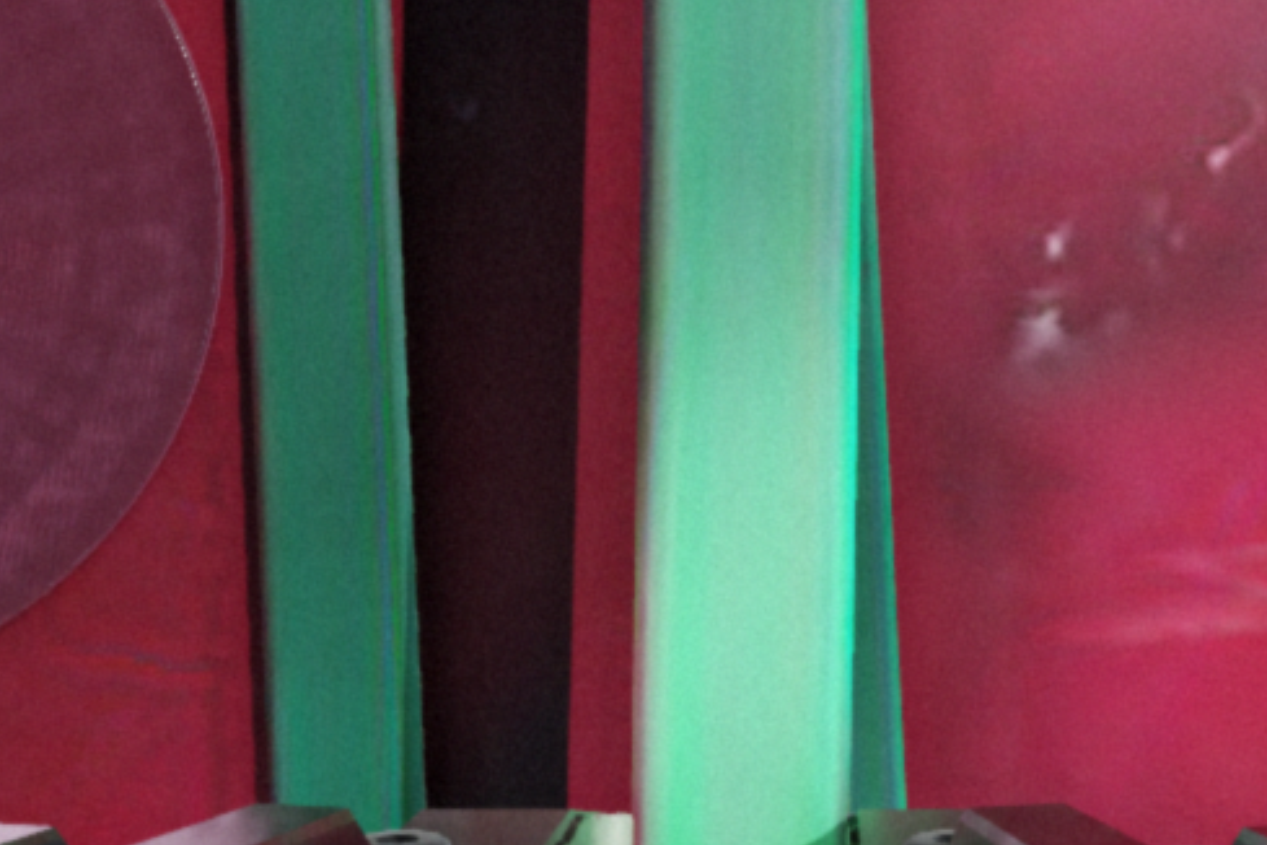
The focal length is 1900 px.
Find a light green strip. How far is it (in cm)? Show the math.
Position in the image: (706, 625)
Edge pixels: (637, 330), (857, 334)
Size in the image = √((857 − 637)² + (334 − 330)²) = 220 px
True size ≈ 1.9 cm
Distance = focal length × true size / size in the image = 1900 × 1.9 / 220 = 16.4 cm
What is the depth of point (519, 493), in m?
0.205
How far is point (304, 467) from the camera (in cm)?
20.1
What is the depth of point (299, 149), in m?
0.202
